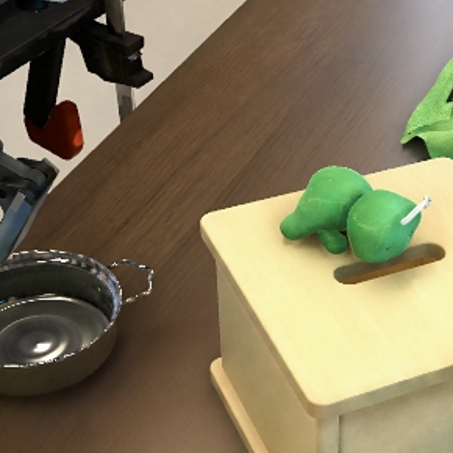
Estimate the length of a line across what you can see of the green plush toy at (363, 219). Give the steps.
True span ≈ 5.9 cm
Opposite edges: (300, 197), (412, 237)
Apparent span = √((412 - 300)² + (237 - 197)²) = 119 px
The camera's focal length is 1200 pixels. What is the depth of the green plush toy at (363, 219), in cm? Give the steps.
Distance from the camera = focal length · true span / apparent span = 1200 · 5.9 / 119 = 59.5 cm
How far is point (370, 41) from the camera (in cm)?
100.1
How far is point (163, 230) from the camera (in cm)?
78.1
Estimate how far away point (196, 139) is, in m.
0.868
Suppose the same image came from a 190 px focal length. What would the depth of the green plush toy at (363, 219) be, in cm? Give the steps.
Distance from the camera = focal length · true span / apparent span = 190 · 5.9 / 119 = 9.4 cm
